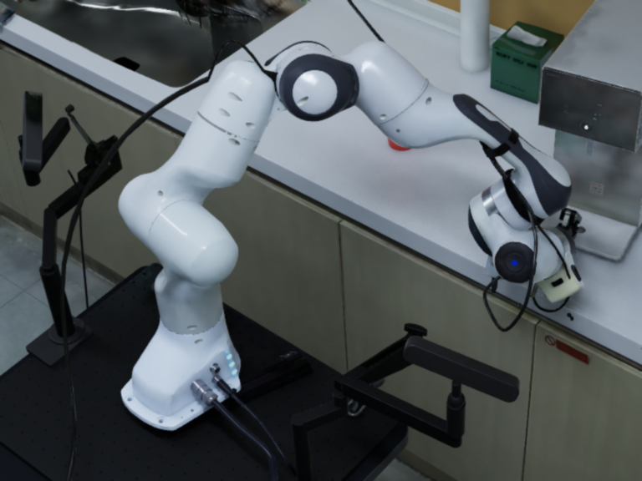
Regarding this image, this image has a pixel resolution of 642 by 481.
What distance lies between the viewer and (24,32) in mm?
3023

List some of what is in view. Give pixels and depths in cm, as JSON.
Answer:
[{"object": "white paper towel roll", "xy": [472, 26], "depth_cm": 271.7}]

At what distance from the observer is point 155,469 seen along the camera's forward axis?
217.9 cm

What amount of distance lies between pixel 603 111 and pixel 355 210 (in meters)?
0.573

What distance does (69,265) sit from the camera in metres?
3.672

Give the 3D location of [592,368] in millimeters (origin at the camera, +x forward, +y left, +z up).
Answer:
(2320, -495, -234)

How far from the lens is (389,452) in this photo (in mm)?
2195

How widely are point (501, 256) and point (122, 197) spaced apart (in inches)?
24.77

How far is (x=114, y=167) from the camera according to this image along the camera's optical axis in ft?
8.126

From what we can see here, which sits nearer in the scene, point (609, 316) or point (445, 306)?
point (609, 316)

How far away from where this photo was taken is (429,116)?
6.564ft

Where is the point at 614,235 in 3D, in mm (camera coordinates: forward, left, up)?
(2351, -543, 9)

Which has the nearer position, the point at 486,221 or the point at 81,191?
the point at 486,221

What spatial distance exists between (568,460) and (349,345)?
564 mm

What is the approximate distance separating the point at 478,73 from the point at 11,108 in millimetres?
1246

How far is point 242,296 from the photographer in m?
3.028

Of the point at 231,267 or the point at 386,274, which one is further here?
the point at 386,274

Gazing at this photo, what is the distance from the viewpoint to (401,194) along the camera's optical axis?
2.508 meters
